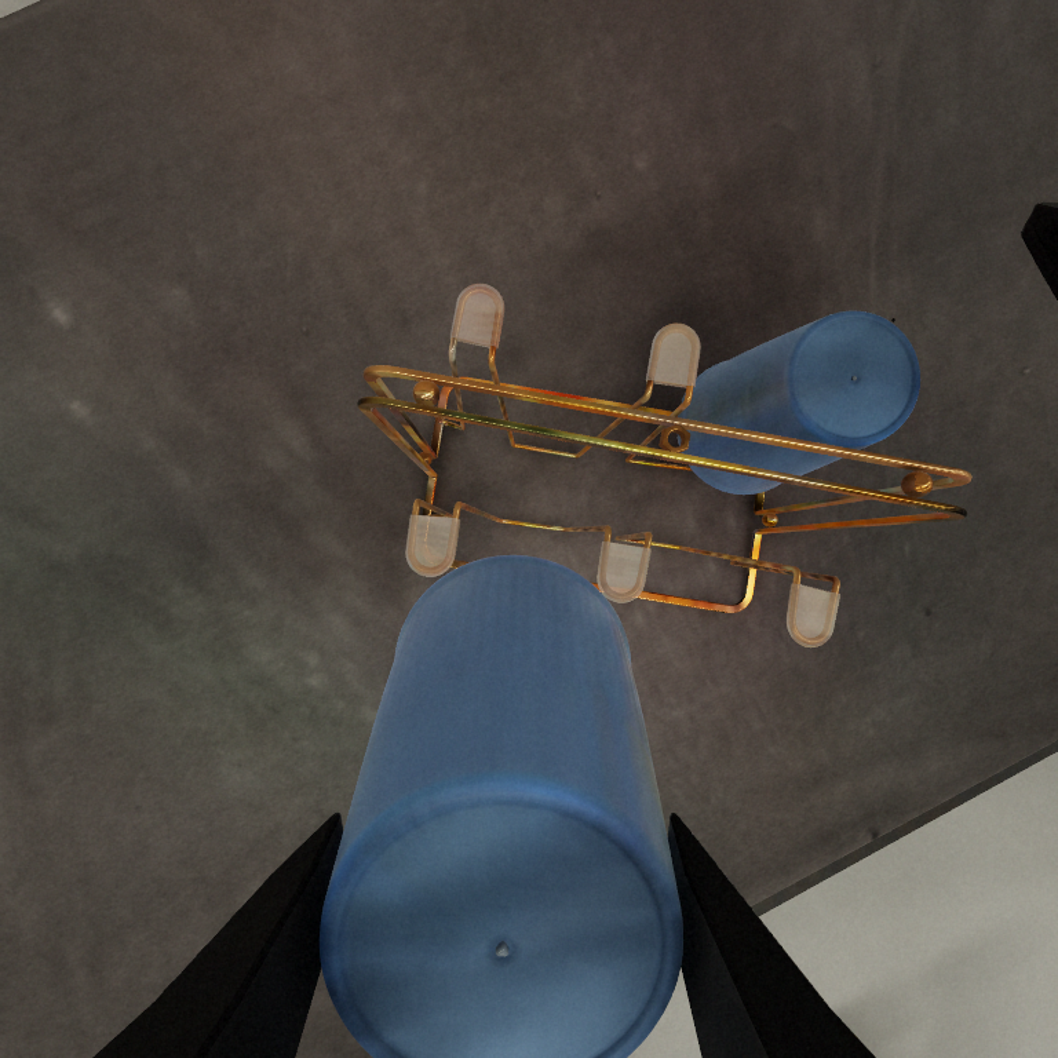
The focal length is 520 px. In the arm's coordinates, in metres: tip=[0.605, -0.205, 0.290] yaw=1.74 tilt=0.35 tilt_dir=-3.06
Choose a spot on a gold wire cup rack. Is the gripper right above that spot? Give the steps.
Gold wire cup rack: pixel (431, 550)
Where the gripper would land: (511, 624)
Gap right in the image ≈ -0.032 m
Gap up in the image ≈ 0.053 m
Image right, in the arm's axes = (cos(yaw), sin(yaw)) = (cos(1.74), sin(1.74)) = (-0.168, 0.986)
Image up, in the arm's axes = (-sin(yaw), cos(yaw)) = (-0.986, -0.168)
Move = gap right × image right + gap up × image up = -0.032 × (-0.168, 0.986) + 0.053 × (-0.986, -0.168) = (-0.047, -0.040) m
New position = tip + move = (0.605, -0.205) + (-0.047, -0.040) = (0.558, -0.245) m
Distance to move = √((-0.047)² + (-0.040)²) = 0.062 m
Lined up (within 0.02 m)? 0.062 ≥ 0.02, so no
